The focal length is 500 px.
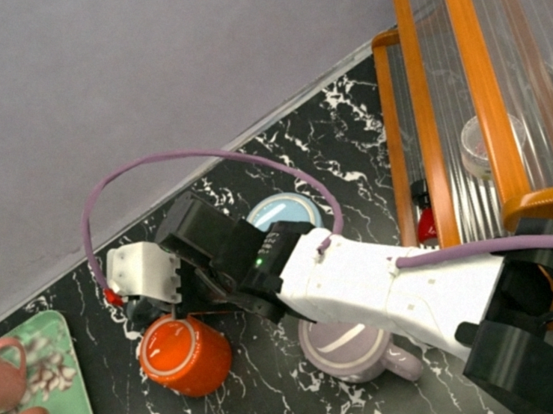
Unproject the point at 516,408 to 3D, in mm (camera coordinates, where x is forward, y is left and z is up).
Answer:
(246, -121, -101)

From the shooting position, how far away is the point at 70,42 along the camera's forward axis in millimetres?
608

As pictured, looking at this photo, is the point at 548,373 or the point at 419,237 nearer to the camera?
the point at 548,373

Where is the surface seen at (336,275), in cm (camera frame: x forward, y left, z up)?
(34.6, -4.2, -4.8)

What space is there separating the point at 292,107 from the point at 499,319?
656 millimetres

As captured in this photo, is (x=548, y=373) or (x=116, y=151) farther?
(x=116, y=151)

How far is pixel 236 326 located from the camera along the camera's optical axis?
67.8 centimetres

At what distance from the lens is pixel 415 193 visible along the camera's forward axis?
627 mm

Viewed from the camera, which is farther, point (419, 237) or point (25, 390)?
point (25, 390)

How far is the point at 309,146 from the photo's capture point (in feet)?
2.589

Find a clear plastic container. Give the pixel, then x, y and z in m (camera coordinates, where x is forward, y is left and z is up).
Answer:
(474,172), at (0.478, -0.193, 0.033)

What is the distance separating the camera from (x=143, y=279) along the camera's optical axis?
0.511m

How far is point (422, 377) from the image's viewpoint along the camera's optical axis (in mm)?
572

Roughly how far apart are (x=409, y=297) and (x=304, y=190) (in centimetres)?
46.8

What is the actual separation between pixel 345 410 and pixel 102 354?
359 mm

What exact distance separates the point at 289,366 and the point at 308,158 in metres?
0.317

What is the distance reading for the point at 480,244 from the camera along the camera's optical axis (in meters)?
0.261

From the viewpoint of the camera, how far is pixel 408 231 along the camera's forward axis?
0.637 metres

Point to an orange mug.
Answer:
[169,351]
